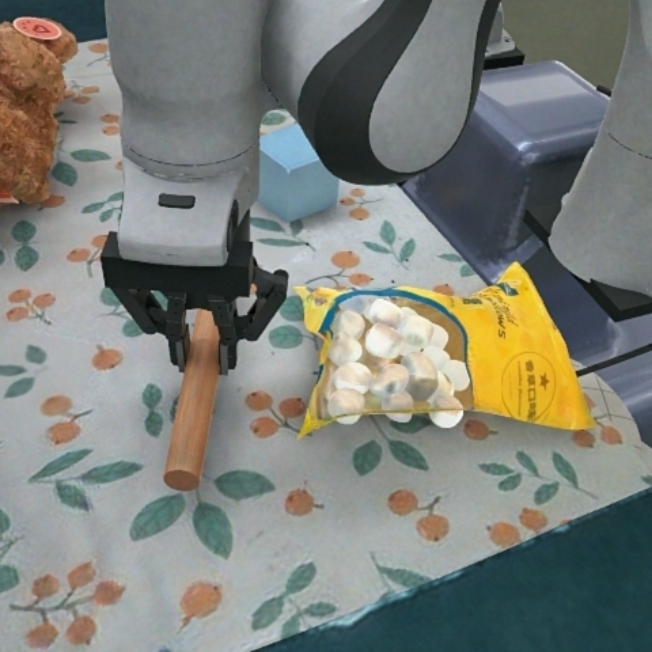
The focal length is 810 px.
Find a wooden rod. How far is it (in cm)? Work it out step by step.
Location: (197, 379)
Edge pixels: (179, 397), (213, 404)
Size in the image = sqrt((213 - 179)**2 + (404 - 397)**2) = 35 px
Real size ~ 2.6 cm
Depth = focal length * real size / size in the image = 810 * 2.6 / 35 = 60.2 cm
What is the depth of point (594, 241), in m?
0.787
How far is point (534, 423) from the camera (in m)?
0.648
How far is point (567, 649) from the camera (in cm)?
53.9
